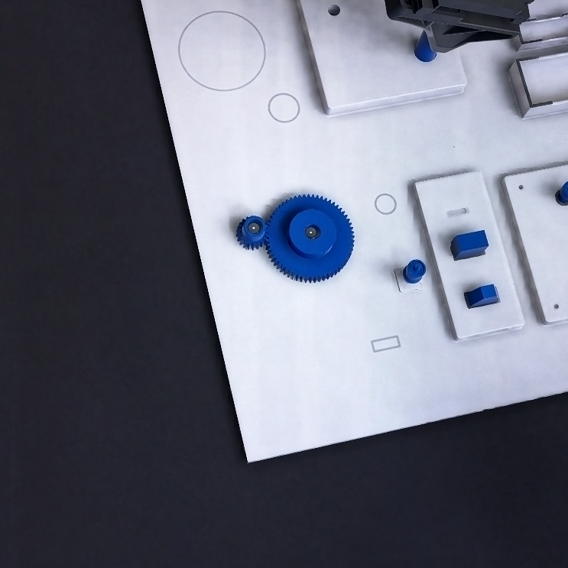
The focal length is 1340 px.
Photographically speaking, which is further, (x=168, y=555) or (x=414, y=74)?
(x=414, y=74)

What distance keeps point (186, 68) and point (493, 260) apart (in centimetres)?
25.9

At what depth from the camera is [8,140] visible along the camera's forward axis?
0.94m

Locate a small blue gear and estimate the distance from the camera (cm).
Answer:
(254, 241), 92.4 cm

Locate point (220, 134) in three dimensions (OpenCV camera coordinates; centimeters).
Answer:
(-4.5, -10.7, 95.5)

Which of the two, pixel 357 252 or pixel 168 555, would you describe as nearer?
pixel 168 555

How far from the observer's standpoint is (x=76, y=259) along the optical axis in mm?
923

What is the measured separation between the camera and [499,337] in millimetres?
939

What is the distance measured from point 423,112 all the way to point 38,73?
10.99 inches

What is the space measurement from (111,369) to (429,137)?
11.21 inches

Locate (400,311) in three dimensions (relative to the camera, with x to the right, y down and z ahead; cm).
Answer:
(8.2, 1.9, 93.5)

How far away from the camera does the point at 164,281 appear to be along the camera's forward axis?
926mm

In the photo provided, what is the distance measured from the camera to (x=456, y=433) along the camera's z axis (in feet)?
3.03

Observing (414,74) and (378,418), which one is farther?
(414,74)

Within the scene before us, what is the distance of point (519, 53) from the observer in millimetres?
1002

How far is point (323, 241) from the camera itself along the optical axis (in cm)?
92.0

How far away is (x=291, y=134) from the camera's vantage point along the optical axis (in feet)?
3.15

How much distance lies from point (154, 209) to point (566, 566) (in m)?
0.37
